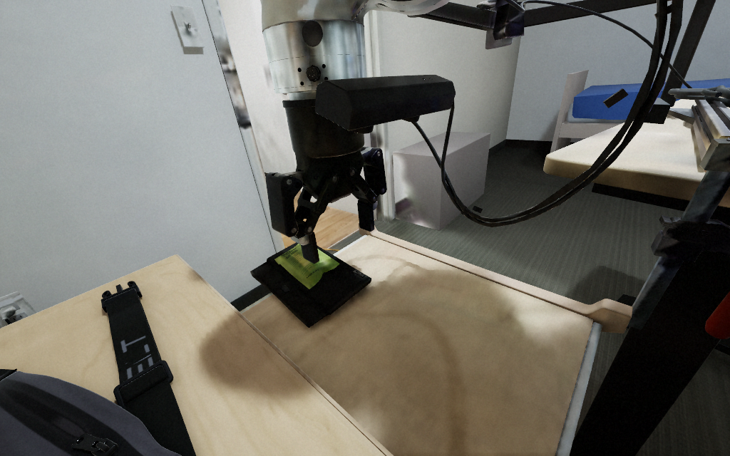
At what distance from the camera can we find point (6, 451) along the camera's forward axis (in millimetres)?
153

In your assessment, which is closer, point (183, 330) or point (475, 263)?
point (183, 330)

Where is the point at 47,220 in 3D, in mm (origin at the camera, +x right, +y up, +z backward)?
(-898, 21, -775)

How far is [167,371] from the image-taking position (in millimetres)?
198

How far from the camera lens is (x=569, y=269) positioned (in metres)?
1.416

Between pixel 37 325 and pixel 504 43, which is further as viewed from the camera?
pixel 504 43

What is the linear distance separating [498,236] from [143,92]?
6.100 feet

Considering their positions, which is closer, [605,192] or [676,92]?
[605,192]

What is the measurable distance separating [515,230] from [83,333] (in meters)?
1.996

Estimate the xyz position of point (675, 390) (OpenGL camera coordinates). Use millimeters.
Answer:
(468, -245, -413)

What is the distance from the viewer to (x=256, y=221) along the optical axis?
125.8 centimetres

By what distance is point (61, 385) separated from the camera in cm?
18.7

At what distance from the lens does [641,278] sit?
1311 mm

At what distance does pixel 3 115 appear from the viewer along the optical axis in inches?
26.66

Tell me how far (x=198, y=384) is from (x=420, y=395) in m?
0.178

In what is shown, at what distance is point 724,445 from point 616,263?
2.837 feet

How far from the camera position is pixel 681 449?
28.96 inches
